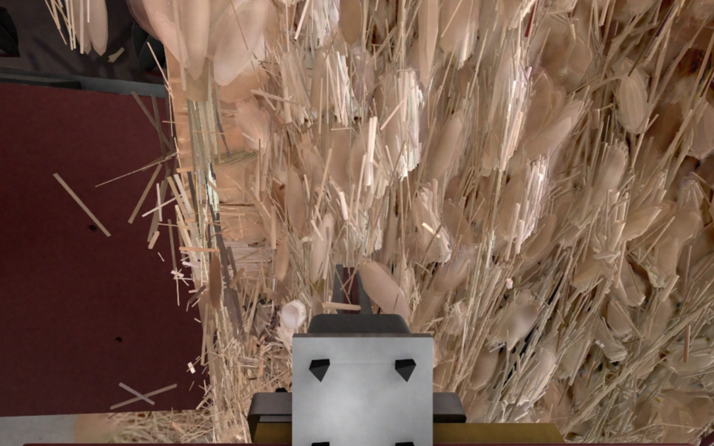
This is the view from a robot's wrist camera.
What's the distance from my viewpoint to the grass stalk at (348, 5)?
Approximately 9.7 cm
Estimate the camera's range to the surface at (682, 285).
Approximately 19.2 cm
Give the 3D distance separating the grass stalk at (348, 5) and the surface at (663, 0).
Approximately 20.5 cm
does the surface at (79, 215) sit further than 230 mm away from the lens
Yep
